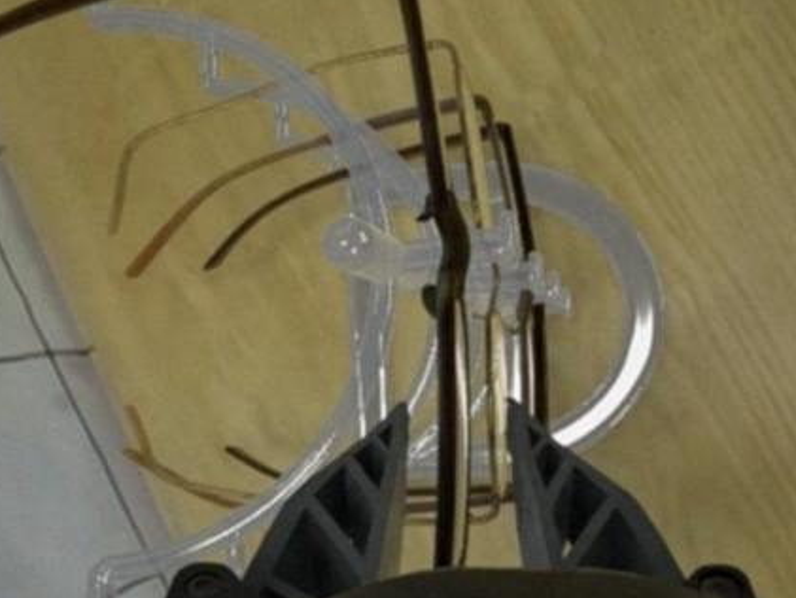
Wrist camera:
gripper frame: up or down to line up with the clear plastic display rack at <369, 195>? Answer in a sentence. In the gripper's own frame, the vertical direction toward the clear plastic display rack at <369, 195> is up.
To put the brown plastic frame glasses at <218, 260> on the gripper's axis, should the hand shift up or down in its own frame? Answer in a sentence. To aim directly at the brown plastic frame glasses at <218, 260>, the end effector must shift, in its own frame, down.
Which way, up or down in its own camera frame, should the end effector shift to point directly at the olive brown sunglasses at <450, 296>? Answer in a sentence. Seen from the hand camera, aiming at the olive brown sunglasses at <450, 296> calls for a shift up.
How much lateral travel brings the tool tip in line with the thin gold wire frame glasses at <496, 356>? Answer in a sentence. The left/right displacement of the thin gold wire frame glasses at <496, 356> relative to the tool tip is 0.5 inches to the right.
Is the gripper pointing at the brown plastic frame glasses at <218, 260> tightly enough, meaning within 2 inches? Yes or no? No
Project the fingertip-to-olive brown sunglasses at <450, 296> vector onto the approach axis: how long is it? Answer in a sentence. Depth-wise, along the approach, the olive brown sunglasses at <450, 296> lie in front of the fingers by 0.5 inches.
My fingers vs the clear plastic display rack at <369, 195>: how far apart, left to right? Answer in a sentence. Taken left-right from the claw, the clear plastic display rack at <369, 195> is located 0.7 inches to the left.
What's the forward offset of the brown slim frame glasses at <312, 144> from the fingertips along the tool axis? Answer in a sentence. Along the gripper's pointing direction, the brown slim frame glasses at <312, 144> lie ahead of the fingertips by 6.5 inches.
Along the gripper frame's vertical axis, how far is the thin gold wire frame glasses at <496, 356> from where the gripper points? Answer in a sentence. The up/down move of the end effector in its own frame that lines it up with the thin gold wire frame glasses at <496, 356> is 1.0 inches down.
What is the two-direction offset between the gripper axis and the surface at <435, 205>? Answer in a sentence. The in-plane displacement from the gripper axis to the surface at <435, 205> amounts to 0.2 inches to the left and 1.4 inches up.
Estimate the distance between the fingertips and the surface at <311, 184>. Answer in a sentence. From the end effector fingertips to the surface at <311, 184> it is 8.5 inches.
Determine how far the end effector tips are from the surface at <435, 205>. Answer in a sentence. Measured from the fingertips, the surface at <435, 205> is 1.8 inches away.
